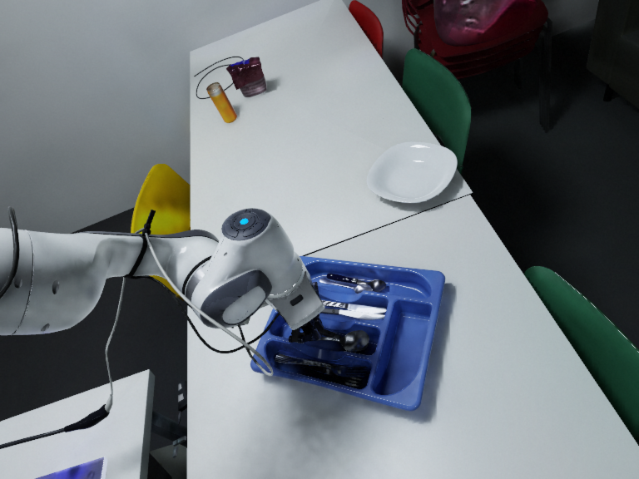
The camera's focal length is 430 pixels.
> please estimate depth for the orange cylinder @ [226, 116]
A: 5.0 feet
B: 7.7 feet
A
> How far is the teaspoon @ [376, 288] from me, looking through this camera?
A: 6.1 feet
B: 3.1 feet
B
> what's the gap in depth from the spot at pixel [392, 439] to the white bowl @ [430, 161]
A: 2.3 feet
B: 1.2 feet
B
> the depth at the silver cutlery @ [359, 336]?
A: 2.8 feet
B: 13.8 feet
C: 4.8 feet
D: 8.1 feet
A
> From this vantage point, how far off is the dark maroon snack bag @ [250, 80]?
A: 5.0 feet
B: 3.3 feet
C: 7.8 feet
A
